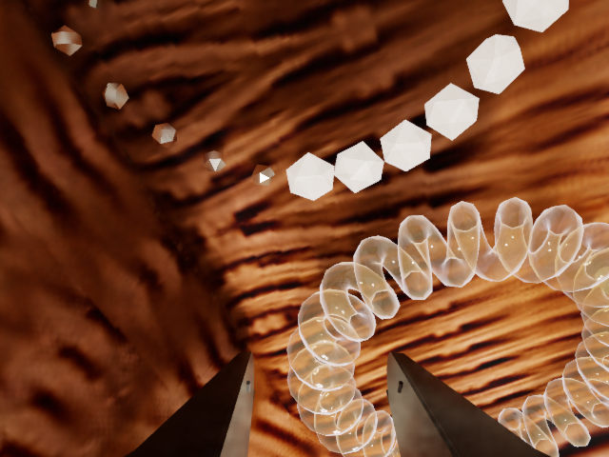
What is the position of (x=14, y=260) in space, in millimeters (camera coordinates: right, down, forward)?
(-28, 3, 44)

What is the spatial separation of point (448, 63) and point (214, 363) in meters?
0.051

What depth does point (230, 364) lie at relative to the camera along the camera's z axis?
0.194 feet

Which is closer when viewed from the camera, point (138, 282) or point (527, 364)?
point (138, 282)

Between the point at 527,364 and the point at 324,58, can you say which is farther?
the point at 527,364

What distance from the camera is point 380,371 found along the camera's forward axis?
7.8cm

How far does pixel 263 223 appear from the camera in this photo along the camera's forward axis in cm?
6.1

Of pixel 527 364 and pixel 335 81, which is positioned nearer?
pixel 335 81

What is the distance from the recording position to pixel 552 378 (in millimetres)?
80

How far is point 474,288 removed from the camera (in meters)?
0.068

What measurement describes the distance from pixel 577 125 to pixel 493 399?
5.2cm

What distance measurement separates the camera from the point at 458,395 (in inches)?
1.93

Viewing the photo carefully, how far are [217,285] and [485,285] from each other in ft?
0.128

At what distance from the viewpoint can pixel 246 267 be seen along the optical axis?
2.53 inches

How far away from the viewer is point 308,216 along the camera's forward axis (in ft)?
0.197

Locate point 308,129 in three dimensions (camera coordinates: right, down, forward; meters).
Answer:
(0.001, -0.012, 0.053)
